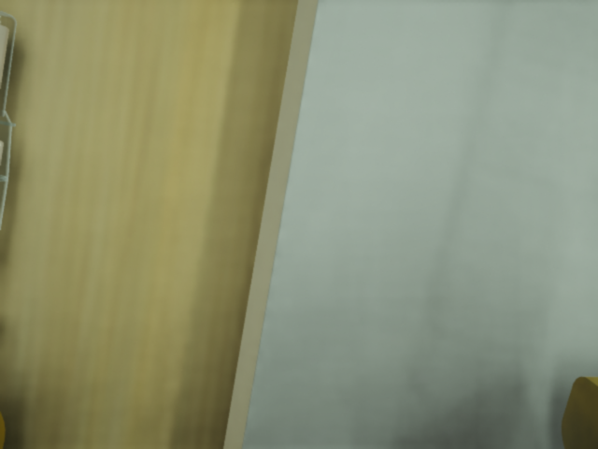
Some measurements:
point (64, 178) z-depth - 10.0 cm
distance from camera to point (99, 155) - 10.1 cm
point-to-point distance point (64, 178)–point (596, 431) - 9.6 cm
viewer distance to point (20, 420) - 10.4 cm
